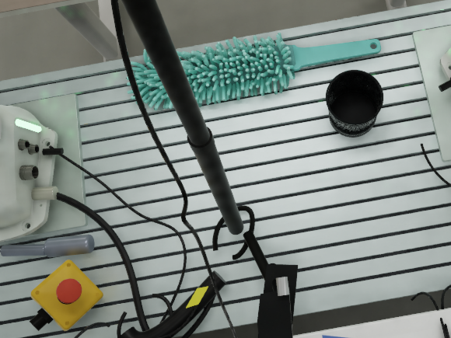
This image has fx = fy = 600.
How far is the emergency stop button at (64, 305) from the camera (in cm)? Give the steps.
Physical size ≈ 7.8 cm
Edges: (42, 281), (78, 320)
Size in the image = √((78 − 42)² + (320 − 281)²) = 53 px
Distance = focal length × physical size / size in the image = 600 × 7.8 / 53 = 88.3 cm
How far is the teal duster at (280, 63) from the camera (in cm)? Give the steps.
Physical size ≈ 9.2 cm
Edges: (276, 35), (285, 88)
Size in the image = √((285 − 276)² + (88 − 35)²) = 54 px
Distance = focal length × physical size / size in the image = 600 × 9.2 / 54 = 102.2 cm
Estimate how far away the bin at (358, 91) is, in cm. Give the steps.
Physical size ≈ 8.4 cm
Edges: (326, 103), (382, 103)
Size in the image = 382 − 326 = 56 px
Distance = focal length × physical size / size in the image = 600 × 8.4 / 56 = 90.0 cm
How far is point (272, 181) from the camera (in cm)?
97.6
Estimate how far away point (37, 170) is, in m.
0.923
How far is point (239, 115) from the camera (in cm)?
100.8
